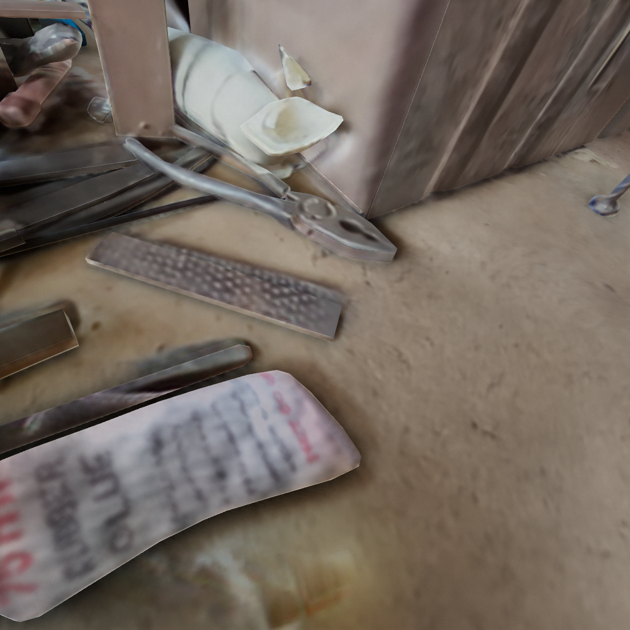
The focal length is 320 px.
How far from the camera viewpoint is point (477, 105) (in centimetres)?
26.1

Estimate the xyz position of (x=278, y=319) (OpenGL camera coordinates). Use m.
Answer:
(-0.021, -0.003, -0.189)

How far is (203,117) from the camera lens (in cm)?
27.3

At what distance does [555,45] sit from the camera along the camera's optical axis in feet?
0.850

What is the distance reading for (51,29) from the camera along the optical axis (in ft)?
0.940

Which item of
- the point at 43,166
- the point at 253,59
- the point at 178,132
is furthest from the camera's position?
the point at 253,59

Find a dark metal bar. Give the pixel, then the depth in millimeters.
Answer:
(25, 425), 126 millimeters

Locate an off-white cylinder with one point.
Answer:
(239, 95)

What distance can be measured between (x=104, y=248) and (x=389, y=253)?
0.613 feet

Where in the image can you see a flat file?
[290,301]

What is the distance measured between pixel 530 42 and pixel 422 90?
0.380 ft

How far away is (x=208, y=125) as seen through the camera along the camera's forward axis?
273 mm

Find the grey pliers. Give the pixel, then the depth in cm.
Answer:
(374, 247), 23.6 cm

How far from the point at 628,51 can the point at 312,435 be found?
1.732 feet

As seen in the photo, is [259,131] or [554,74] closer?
[259,131]

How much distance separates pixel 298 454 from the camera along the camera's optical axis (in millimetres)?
131

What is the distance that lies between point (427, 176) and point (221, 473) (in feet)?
0.911

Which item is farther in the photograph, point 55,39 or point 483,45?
point 55,39

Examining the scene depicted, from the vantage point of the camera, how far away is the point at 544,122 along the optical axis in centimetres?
35.8

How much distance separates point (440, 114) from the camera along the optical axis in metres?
0.230

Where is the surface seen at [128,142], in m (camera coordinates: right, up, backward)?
(-0.148, 0.138, -0.258)
